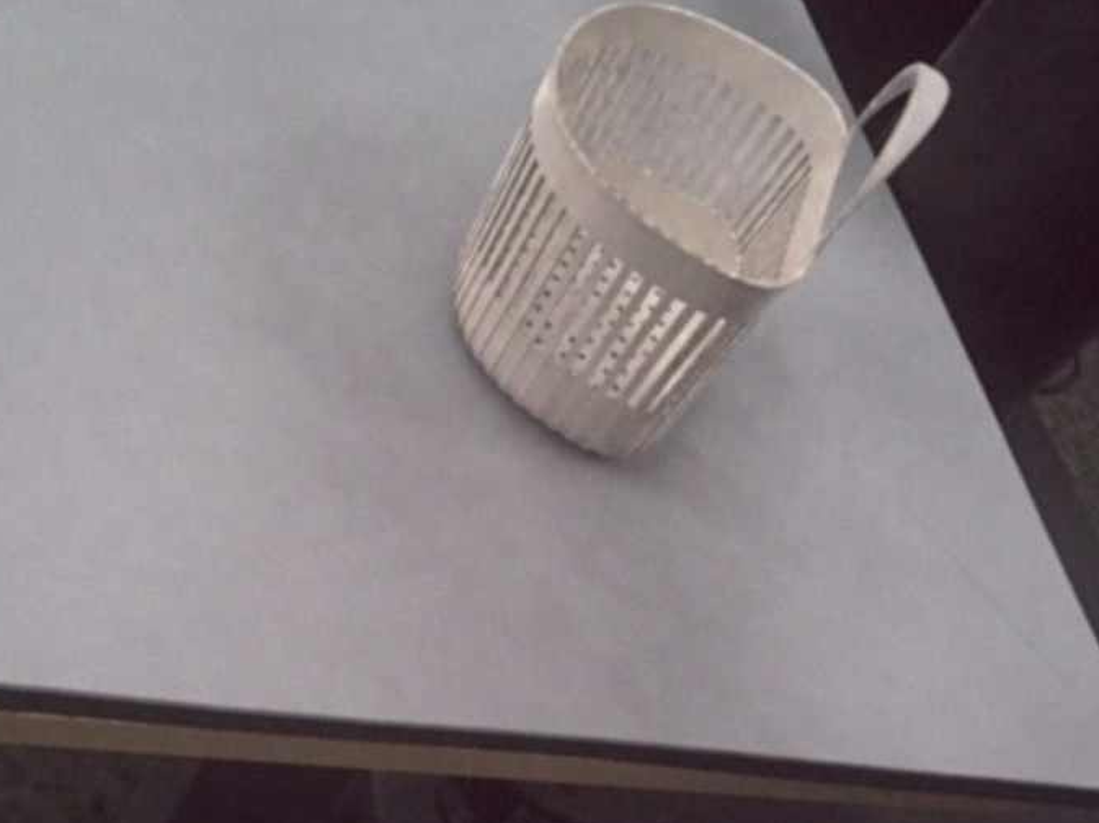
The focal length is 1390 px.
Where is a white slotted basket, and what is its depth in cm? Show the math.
Pixel: (706, 284)
Edges: (543, 79), (788, 289)
Span in the image = √((788 - 543)² + (289 - 79)²) = 323 px
Actual span ≈ 11.0 cm
Depth = focal length × actual span / span in the image = 1390 × 11.0 / 323 = 47.3 cm
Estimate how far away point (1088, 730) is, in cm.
54.2
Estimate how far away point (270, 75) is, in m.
0.588
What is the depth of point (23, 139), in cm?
50.4
